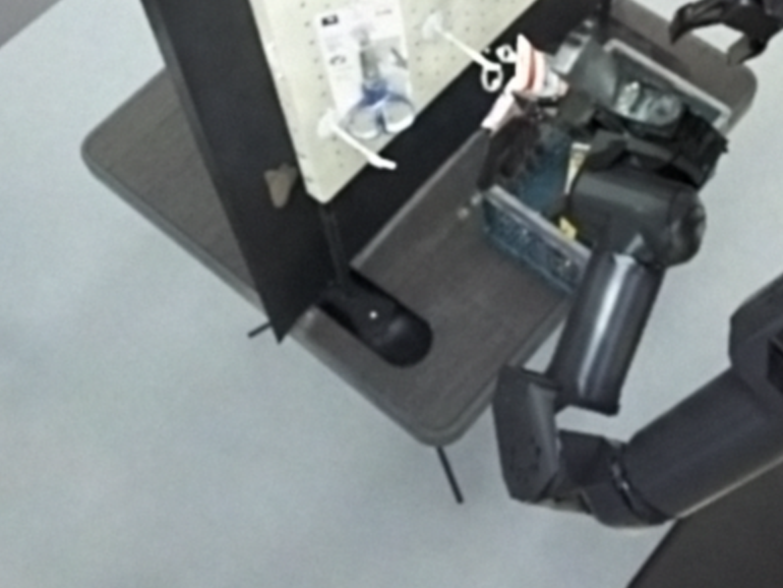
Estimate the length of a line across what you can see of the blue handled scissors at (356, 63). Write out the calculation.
Physical span ≈ 7.9 cm
Edges: (326, 70), (406, 54)
Span in pixels = sqrt((406 - 326)^2 + (70 - 54)^2) = 82 px
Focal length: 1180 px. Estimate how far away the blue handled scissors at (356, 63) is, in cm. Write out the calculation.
Distance = focal length * physical span / span in pixels = 1180 * 7.9 / 82 = 113.7 cm
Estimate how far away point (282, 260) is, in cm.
150.2
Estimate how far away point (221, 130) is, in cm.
122.1
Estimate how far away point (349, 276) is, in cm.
166.3
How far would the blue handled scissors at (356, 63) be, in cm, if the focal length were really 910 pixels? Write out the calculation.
Distance = focal length * physical span / span in pixels = 910 * 7.9 / 82 = 87.7 cm
